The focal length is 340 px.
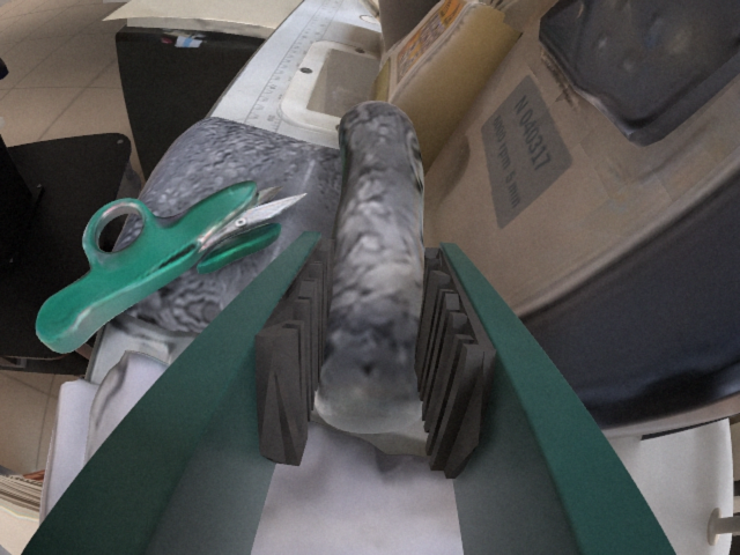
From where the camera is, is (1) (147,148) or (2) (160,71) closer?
(2) (160,71)

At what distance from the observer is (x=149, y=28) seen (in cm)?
44.6

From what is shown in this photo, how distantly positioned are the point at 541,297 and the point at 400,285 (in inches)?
1.48

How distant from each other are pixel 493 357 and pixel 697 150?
2.39 inches

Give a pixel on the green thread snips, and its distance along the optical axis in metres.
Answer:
(65,326), 0.078 metres

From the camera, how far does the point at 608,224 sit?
0.210 feet

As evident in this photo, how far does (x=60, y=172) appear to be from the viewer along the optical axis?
0.446m

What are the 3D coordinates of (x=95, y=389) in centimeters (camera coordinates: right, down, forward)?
(-9.4, 3.8, 8.7)

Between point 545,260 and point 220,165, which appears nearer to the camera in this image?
point 545,260

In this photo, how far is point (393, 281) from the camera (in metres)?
0.080

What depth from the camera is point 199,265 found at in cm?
10.9

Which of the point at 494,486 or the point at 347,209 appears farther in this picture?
the point at 347,209

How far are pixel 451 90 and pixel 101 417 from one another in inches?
7.53

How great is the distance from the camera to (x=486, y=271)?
11.0 centimetres

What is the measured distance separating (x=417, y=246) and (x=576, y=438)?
0.073 m

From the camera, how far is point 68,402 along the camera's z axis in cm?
8.0

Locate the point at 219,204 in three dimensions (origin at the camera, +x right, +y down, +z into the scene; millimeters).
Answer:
(-58, -28, 121)

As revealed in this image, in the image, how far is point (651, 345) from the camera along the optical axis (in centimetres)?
5.0
